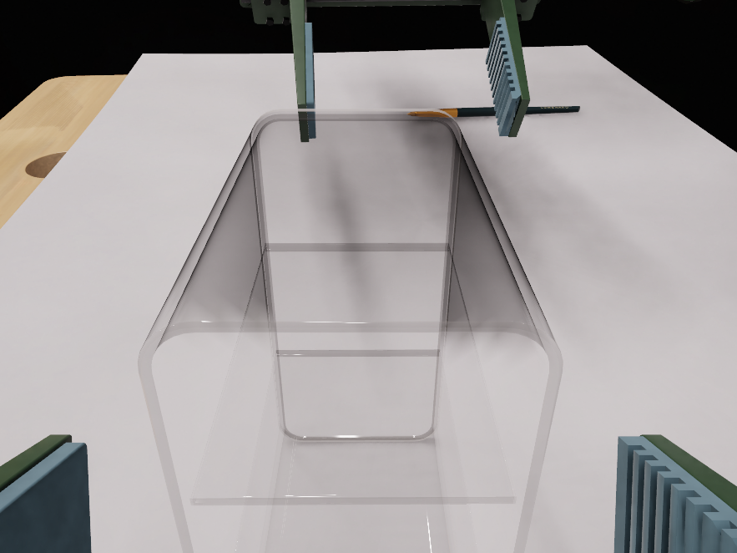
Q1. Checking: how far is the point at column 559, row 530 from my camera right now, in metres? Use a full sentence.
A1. The z-distance from the camera to the point at column 559, row 530 is 0.208 m.

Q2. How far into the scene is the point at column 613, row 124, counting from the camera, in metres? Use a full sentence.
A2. In camera coordinates, the point at column 613, row 124 has a depth of 0.522 m.

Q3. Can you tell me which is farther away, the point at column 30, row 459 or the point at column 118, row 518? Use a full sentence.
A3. When the point at column 30, row 459 and the point at column 118, row 518 are compared by camera distance, the farther is the point at column 118, row 518.

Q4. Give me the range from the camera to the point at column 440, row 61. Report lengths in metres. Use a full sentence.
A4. Looking through the camera, the point at column 440, row 61 is about 0.680 m away.

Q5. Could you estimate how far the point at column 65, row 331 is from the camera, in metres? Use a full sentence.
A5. In camera coordinates, the point at column 65, row 331 has a depth of 0.293 m.

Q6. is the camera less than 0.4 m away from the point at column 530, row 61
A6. No.

